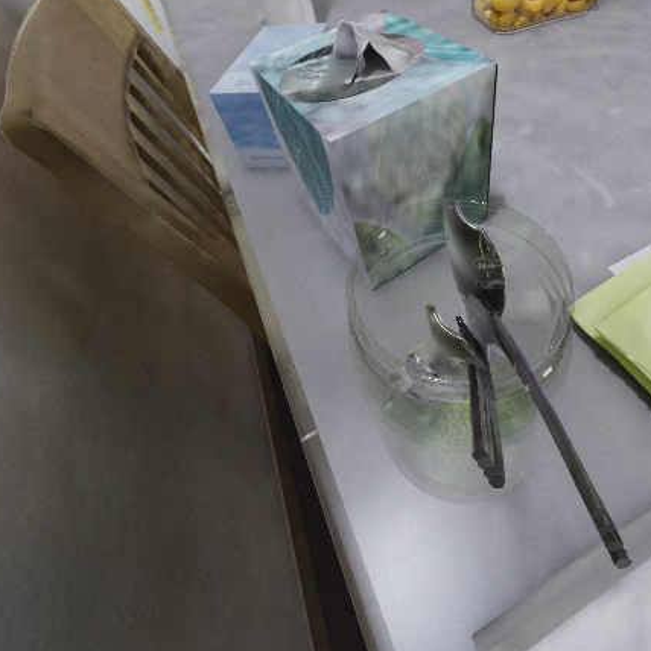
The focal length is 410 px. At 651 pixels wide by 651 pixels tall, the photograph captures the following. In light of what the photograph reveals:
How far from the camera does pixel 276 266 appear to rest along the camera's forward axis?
0.322m

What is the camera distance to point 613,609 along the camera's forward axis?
8.6cm

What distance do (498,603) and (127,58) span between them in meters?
0.614

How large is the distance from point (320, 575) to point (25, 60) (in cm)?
92.4

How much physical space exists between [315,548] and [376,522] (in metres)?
0.793

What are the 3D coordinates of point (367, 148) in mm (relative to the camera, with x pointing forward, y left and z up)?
(192, -23, 92)

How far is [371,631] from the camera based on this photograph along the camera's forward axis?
0.212 m

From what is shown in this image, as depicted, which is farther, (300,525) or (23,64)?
(300,525)

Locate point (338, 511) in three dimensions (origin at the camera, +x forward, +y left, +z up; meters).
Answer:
(0.236, -0.012, -0.084)

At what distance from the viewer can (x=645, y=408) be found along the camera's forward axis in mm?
210

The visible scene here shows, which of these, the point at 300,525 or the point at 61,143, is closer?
the point at 61,143

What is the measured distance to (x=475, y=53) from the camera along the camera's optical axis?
190mm

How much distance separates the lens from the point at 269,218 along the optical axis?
1.149 feet

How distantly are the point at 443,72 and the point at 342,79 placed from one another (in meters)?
0.056

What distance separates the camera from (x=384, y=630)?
0.690 feet

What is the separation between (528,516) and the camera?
209 mm

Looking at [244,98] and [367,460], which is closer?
[367,460]

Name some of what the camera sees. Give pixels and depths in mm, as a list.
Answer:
- chair [43,116]: 265 mm
- utensil [492,320]: 101 mm
- teal tissue box [423,96]: 182 mm
